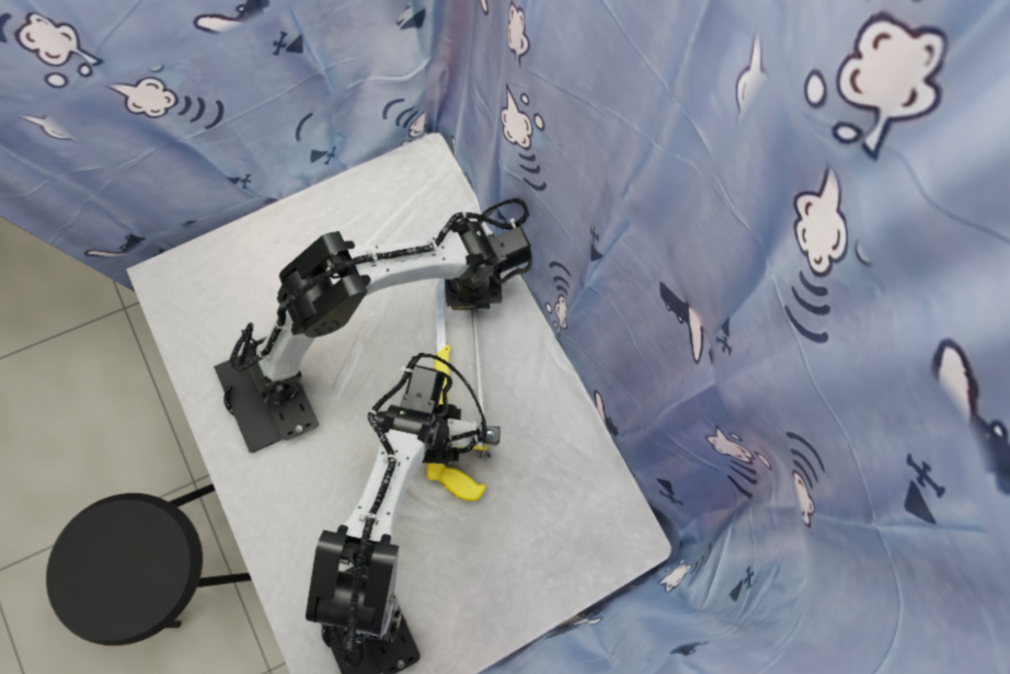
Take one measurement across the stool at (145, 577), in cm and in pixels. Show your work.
Physical span: about 32.1 cm
Opposite edges: (112, 495), (165, 627)
Span in the image = sqrt((165 - 112)^2 + (627 - 495)^2) = 142 px
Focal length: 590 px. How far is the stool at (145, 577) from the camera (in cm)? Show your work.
Depth = focal length * physical span / span in the image = 590 * 32.1 / 142 = 133.4 cm
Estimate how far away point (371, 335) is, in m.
1.18
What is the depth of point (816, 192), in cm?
46.8
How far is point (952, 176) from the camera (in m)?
0.33
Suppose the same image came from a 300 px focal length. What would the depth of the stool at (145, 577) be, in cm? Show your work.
Depth = focal length * physical span / span in the image = 300 * 32.1 / 142 = 67.8 cm
